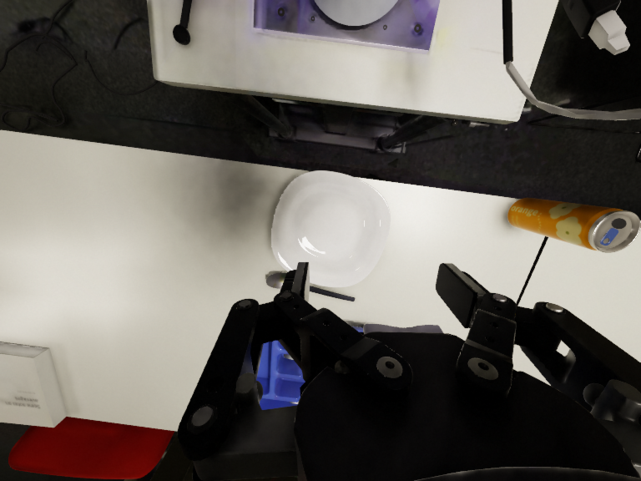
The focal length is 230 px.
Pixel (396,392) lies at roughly 5.8 cm from the camera.
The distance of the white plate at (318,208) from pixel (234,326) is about 36.0 cm.
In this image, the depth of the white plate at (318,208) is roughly 43.5 cm.
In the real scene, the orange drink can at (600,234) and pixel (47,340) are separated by 110.7 cm, point to point.
